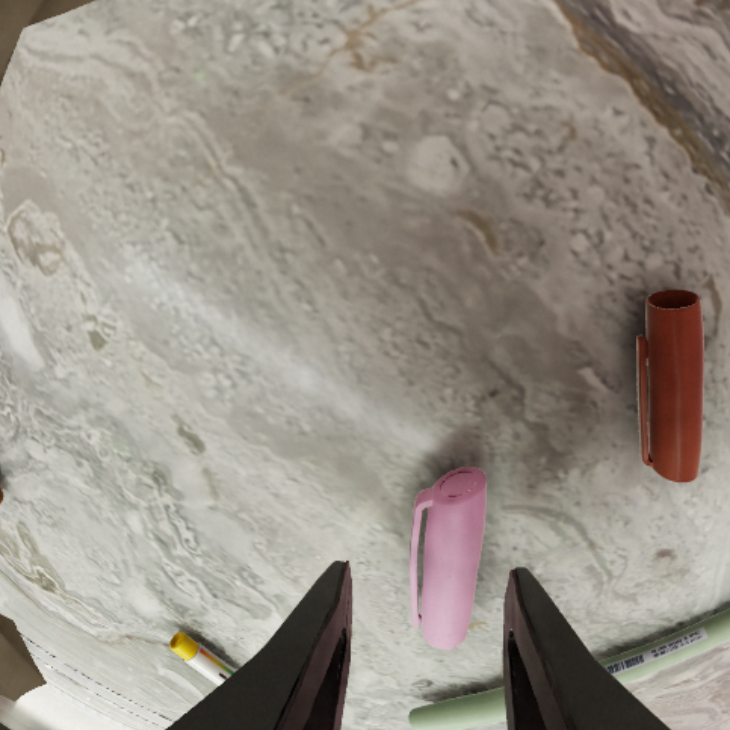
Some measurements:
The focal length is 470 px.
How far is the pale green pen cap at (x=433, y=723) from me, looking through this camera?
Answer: 5.7 inches
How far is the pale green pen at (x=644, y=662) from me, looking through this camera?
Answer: 5.2 inches
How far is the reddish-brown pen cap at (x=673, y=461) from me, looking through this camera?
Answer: 3.5 inches
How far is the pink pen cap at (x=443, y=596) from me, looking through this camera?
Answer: 4.2 inches
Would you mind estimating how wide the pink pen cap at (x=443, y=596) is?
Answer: 0.6 inches
